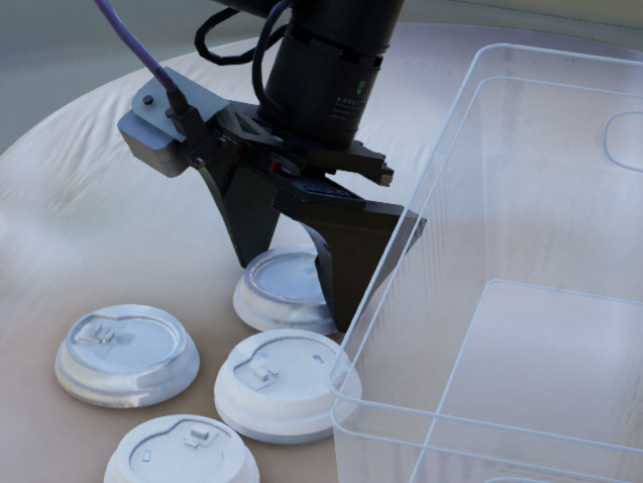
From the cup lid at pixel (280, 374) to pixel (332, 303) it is 0.06 m.
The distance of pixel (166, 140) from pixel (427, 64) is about 0.42 m.
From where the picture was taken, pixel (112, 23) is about 1.19 m away.
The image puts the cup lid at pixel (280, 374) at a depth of 1.24 m.
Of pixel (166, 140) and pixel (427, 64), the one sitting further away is pixel (427, 64).
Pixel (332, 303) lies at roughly 1.28 m from the camera.
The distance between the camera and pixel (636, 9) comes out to 1.61 m.
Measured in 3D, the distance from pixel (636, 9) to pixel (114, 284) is 0.48 m.
